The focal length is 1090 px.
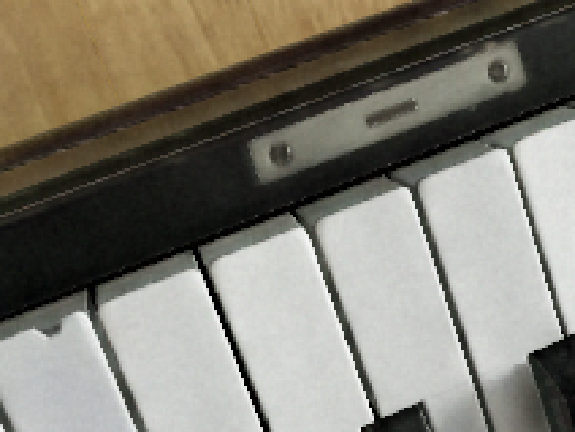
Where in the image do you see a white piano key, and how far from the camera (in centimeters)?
[174,384], 23.4 centimeters

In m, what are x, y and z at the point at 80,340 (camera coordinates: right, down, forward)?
(-0.042, 0.025, 0.229)

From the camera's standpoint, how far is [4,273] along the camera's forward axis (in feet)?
0.801

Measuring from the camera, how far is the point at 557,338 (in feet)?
0.815

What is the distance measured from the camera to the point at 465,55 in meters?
0.253

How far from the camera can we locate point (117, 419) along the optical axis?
0.234 m

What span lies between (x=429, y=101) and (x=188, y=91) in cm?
7.8

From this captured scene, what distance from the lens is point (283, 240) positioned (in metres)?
0.232

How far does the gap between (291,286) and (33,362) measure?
0.054 m

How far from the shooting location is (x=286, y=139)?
24.9cm

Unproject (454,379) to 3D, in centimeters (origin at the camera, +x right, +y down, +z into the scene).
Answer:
(3.8, 3.7, 24.6)

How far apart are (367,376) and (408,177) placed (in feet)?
0.148

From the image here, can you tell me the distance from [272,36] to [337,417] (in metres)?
0.764

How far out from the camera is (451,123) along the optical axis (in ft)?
0.838

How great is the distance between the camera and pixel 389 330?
0.789ft
